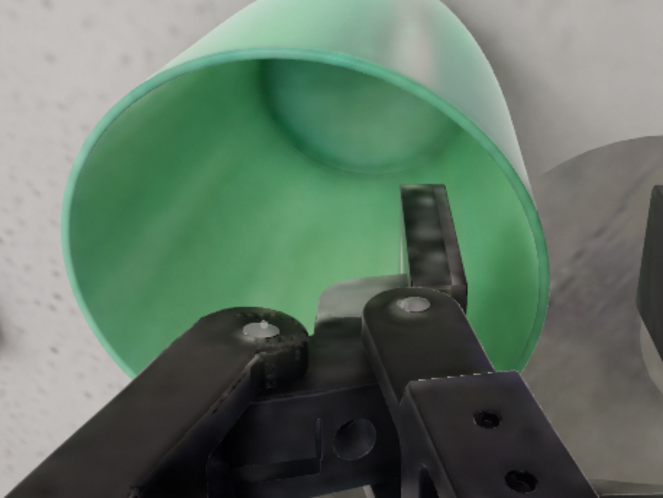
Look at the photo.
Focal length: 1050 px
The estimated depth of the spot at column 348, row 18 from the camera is 16 centimeters.
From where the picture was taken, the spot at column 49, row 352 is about 29 centimeters away.
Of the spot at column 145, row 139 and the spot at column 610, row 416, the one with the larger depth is the spot at column 610, row 416.
